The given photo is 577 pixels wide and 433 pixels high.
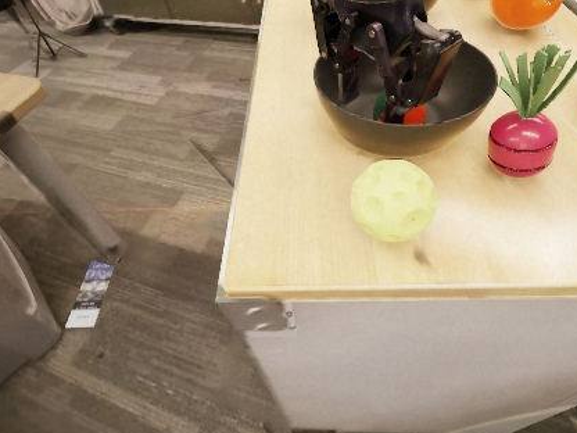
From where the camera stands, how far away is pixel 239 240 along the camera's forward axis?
0.32 metres

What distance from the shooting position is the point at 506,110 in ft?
1.27

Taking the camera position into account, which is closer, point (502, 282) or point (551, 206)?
point (502, 282)

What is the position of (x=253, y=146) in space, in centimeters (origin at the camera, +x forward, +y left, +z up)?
(39.2, 3.9, 7.7)

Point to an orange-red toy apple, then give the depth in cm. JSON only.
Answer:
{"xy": [518, 4], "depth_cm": 43.3}

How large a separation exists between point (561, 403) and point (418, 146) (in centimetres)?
51.5

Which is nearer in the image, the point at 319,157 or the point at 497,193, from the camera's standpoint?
the point at 497,193

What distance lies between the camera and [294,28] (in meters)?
0.54

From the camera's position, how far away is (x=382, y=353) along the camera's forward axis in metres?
0.41

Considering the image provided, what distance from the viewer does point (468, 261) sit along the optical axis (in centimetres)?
29.2

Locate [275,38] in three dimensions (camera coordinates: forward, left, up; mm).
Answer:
(530, 20, 271)

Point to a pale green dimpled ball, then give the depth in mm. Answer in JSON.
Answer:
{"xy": [382, 190], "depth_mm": 264}

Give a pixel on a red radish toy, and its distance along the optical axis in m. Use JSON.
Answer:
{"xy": [529, 163], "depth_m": 0.303}

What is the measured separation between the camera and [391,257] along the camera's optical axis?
0.30 m

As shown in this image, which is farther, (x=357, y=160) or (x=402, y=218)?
(x=357, y=160)

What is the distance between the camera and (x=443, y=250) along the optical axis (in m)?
0.30

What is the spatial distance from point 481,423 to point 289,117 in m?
0.70

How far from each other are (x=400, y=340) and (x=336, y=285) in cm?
13.4

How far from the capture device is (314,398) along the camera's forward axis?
0.61 m

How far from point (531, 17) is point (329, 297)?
439 millimetres
